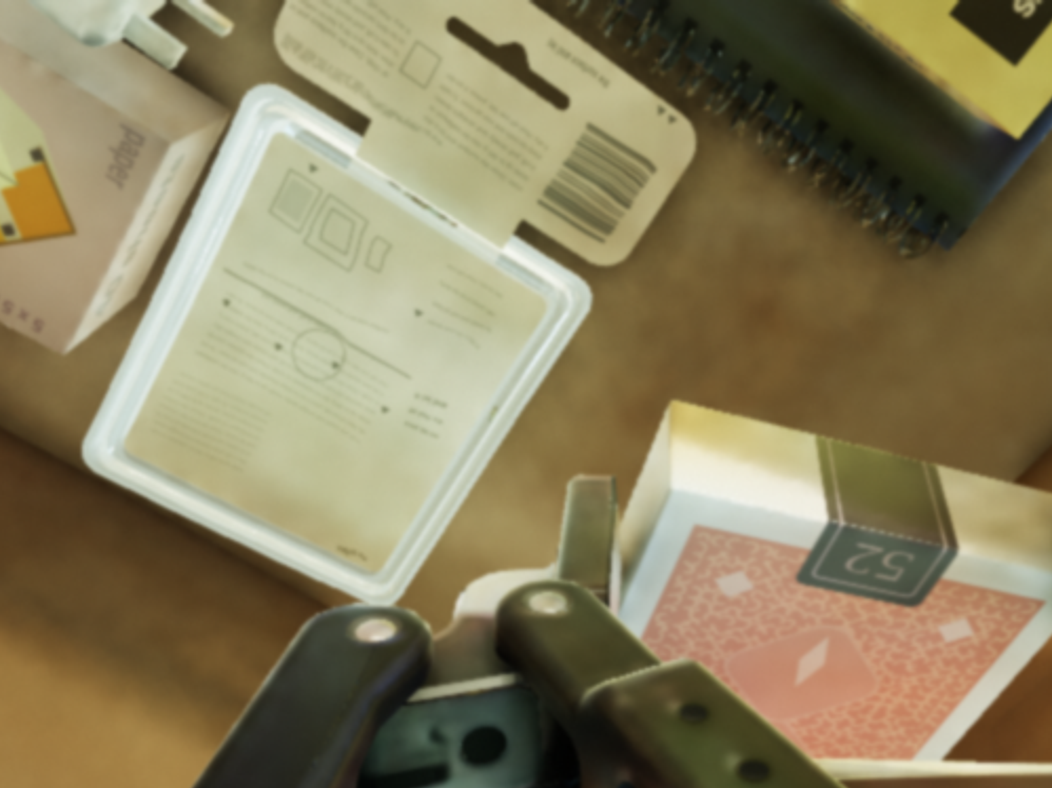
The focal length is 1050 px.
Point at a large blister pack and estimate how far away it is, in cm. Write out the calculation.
Location: (342, 251)
Edge pixels: (205, 183), (556, 358)
Span in the image = sqrt((556 - 205)^2 + (358 - 183)^2) = 392 px
Physical span: about 9.9 cm
Distance = focal length * physical span / span in the image = 1050 * 9.9 / 392 = 26.5 cm
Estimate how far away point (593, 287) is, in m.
0.301
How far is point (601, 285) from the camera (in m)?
0.301
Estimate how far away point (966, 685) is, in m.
0.169
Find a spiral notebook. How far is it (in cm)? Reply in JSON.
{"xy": [854, 131], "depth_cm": 27.4}
